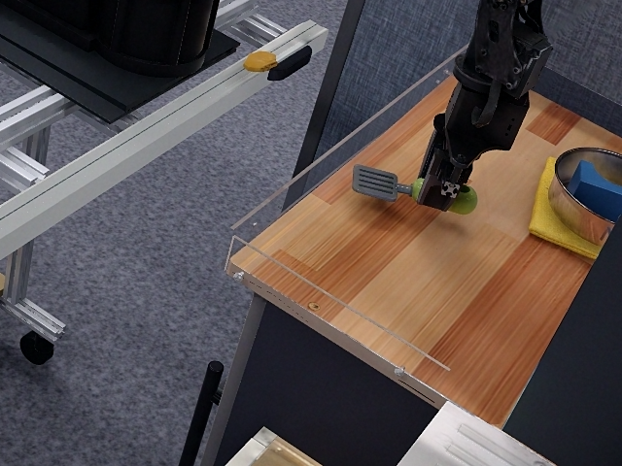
please estimate depth for the yellow napkin at pixel (547, 227)
A rough figure will do.
approx. 86 cm
please estimate depth for point (183, 243)
A rough figure will do.
approx. 168 cm
please estimate depth for point (212, 195)
A rough figure will do.
approx. 178 cm
please estimate depth for point (79, 414)
A rough figure will do.
approx. 139 cm
